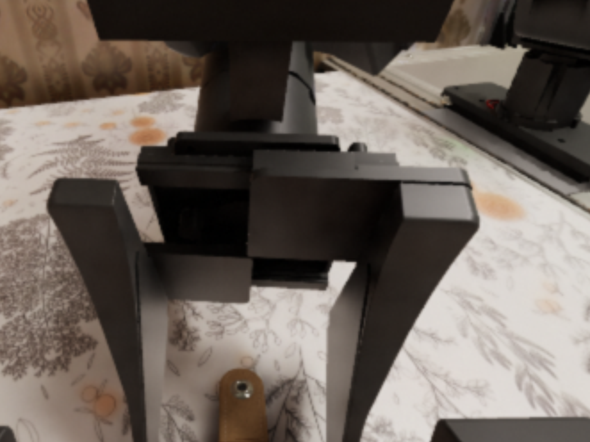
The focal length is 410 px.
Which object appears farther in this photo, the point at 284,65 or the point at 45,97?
the point at 45,97

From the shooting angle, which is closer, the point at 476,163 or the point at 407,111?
the point at 476,163

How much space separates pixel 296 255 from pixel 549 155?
1.189 feet

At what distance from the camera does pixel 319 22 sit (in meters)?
0.109

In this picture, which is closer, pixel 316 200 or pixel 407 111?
pixel 316 200

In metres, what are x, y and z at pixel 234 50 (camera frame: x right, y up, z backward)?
(-0.021, 0.055, -0.132)

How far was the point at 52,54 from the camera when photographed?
0.491 m

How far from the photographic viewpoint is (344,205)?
12.9cm

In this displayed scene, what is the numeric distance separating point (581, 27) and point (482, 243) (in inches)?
7.83

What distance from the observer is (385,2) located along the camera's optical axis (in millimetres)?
106

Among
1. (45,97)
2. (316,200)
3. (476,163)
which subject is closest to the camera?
(316,200)

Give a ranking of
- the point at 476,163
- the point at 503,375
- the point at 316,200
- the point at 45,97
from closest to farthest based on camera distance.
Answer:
the point at 316,200, the point at 503,375, the point at 476,163, the point at 45,97

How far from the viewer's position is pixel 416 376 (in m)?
0.229

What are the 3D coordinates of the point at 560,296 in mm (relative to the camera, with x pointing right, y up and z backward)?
(158, -47, -293)

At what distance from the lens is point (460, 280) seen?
0.293m

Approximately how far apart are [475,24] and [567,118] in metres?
0.391

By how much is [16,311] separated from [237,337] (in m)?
0.137

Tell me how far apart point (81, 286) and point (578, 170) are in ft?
1.360

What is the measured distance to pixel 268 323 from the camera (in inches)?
9.54

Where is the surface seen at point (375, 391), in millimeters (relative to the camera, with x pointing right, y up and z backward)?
(25, -57, -145)

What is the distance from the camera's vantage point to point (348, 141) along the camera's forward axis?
0.446m

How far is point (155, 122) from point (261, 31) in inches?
14.89

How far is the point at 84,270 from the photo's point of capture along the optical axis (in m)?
0.121
